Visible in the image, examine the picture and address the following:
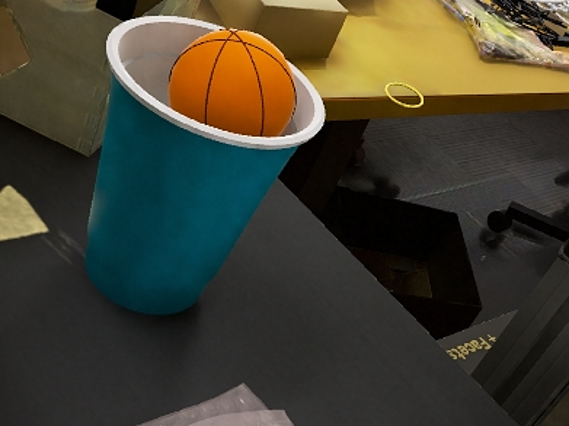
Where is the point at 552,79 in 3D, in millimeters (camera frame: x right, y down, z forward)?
(285, -143, 865)

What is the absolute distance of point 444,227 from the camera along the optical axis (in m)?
1.251

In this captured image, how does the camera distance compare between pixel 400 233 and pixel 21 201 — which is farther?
pixel 400 233

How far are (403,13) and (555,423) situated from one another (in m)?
0.479

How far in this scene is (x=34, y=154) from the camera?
47.2 cm

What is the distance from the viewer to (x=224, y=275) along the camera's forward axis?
453 mm

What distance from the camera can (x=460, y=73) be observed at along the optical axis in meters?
0.773

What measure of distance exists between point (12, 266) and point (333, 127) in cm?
64.5

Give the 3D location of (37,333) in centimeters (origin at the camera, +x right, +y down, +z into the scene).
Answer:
(-11.2, 5.4, 37.3)

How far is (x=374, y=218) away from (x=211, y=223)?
2.845 ft

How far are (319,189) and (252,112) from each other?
0.728 metres

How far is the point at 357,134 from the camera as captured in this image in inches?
41.25

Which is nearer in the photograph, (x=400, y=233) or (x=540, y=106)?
(x=540, y=106)

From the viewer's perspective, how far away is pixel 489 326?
64.1cm

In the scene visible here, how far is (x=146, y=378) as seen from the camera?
1.234 feet

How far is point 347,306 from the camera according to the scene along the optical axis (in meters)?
0.472

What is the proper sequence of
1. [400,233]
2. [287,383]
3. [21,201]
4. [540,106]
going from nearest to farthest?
1. [287,383]
2. [21,201]
3. [540,106]
4. [400,233]

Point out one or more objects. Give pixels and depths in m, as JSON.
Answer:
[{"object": "teal cup", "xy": [201, 189], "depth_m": 0.350}]
